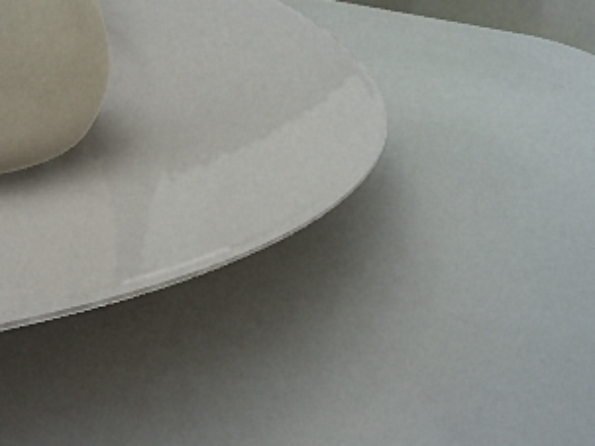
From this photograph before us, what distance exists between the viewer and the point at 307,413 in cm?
11.8

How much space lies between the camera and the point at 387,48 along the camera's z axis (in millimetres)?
351

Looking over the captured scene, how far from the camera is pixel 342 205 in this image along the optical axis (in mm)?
189

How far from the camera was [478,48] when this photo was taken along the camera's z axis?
0.400 m

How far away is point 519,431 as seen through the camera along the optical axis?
12.8cm

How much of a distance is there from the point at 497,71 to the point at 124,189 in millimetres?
258

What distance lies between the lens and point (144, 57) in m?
0.228

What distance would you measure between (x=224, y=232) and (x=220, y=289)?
27mm

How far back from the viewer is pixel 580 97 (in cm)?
35.5

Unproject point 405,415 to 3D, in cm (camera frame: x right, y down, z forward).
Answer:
(1.6, 2.9, 12.4)

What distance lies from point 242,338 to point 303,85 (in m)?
0.092

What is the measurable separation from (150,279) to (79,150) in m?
0.074

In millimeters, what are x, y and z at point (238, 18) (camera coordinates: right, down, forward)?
(-19, -64, 255)

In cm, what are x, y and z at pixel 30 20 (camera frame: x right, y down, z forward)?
(-4.5, -3.4, 13.4)

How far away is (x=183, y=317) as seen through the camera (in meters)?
0.131

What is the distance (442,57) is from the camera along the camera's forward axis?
0.360m

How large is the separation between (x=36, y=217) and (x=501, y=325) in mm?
88
